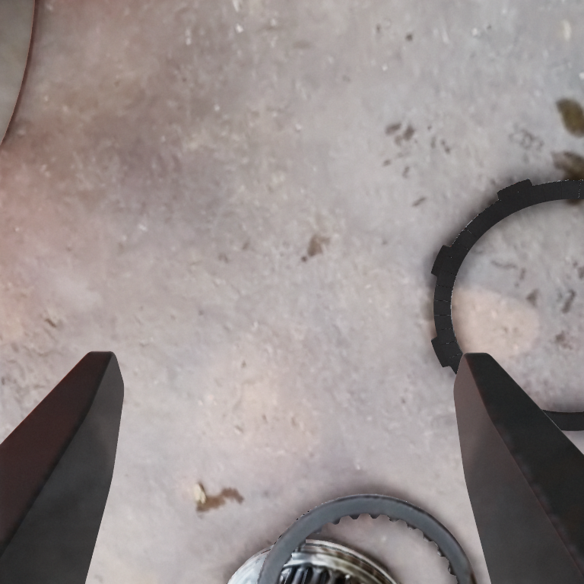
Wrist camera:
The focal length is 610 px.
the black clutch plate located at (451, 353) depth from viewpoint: 29 centimeters
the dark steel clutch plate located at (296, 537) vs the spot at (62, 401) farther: The dark steel clutch plate located at (296, 537)
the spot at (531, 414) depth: 9 centimeters
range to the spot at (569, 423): 28 centimeters
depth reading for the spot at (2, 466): 8 centimeters
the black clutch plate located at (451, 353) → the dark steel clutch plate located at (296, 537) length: 12 centimeters
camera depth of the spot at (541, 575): 7 centimeters
